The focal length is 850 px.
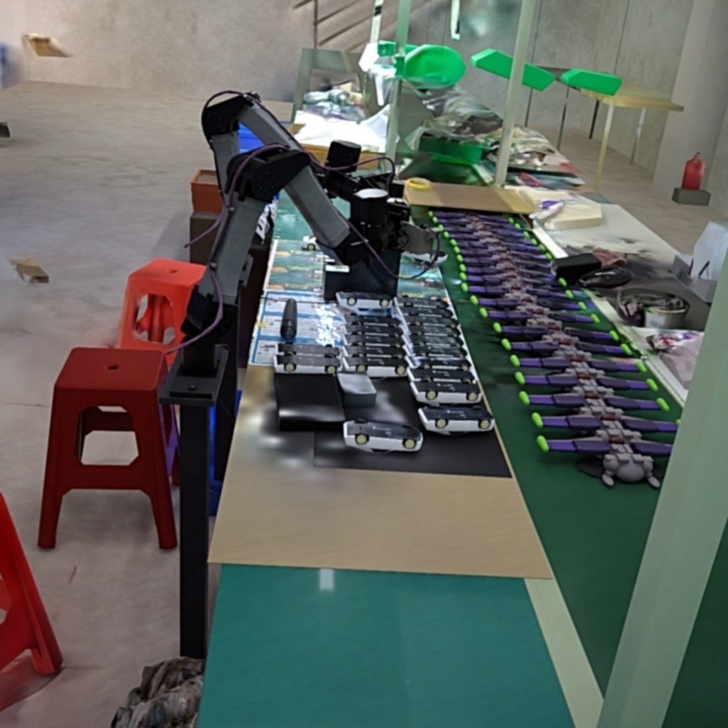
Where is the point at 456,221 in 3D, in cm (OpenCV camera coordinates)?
(29.6, -45.5, 272.7)

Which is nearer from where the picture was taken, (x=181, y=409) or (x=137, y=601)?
(x=181, y=409)

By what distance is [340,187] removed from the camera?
1989 mm

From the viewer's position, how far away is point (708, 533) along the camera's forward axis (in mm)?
667

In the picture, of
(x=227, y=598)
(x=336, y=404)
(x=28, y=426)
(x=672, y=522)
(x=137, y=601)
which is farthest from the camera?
(x=28, y=426)

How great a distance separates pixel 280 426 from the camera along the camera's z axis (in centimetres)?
143.6

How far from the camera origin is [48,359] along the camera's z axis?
3.273 metres

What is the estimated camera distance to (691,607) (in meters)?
0.697

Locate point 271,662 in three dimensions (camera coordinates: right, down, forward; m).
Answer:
(-0.104, 0.336, 0.961)

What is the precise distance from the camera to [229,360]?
224.0 cm

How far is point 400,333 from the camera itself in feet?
5.935

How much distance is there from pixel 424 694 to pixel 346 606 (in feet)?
0.534

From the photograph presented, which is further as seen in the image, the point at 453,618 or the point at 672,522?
the point at 453,618

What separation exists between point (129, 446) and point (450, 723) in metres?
2.030

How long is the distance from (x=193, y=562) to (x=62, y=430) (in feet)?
2.012

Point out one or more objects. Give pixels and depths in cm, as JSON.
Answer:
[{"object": "black rectangular block", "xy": [315, 412], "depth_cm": 146.7}]

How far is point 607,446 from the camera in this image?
1430 mm

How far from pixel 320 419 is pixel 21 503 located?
1.348 meters
